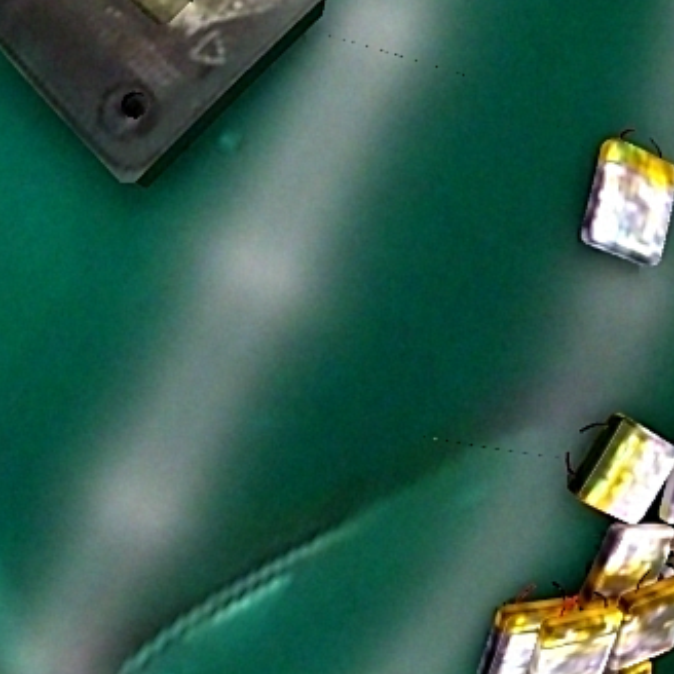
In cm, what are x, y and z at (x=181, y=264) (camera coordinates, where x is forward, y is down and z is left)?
(8.5, -1.1, 2.4)

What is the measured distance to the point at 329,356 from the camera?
0.090 meters

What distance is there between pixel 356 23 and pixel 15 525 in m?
0.106

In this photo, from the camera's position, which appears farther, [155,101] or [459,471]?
[459,471]

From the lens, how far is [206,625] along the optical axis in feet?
0.312

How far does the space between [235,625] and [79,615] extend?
1.12 inches

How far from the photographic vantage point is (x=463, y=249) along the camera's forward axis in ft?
0.295

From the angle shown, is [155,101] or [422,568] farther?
[422,568]

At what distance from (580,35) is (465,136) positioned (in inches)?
1.24

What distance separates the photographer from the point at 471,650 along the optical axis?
10.2 cm

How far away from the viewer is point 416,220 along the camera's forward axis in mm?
88

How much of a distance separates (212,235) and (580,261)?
6.2 centimetres

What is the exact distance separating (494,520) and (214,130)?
0.082 m

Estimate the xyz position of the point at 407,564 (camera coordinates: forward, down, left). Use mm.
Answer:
(97, 41, -13)

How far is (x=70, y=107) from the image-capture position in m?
0.072

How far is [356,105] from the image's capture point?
85 millimetres

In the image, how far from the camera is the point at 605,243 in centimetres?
8.8

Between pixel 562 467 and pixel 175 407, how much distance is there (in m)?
0.067

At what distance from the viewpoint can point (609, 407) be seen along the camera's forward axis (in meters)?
0.097

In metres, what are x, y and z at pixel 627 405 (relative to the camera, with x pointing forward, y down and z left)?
(0.098, 0.016, -0.053)
